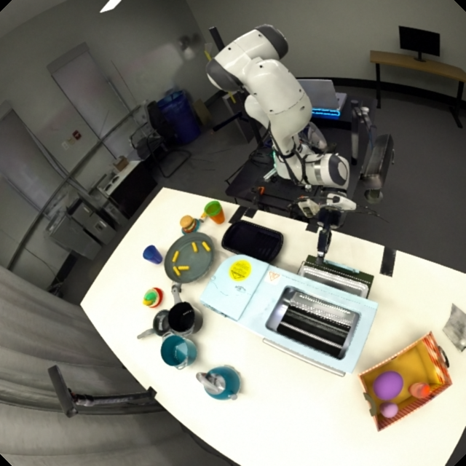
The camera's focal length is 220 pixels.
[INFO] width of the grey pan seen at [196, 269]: 9.9 inches
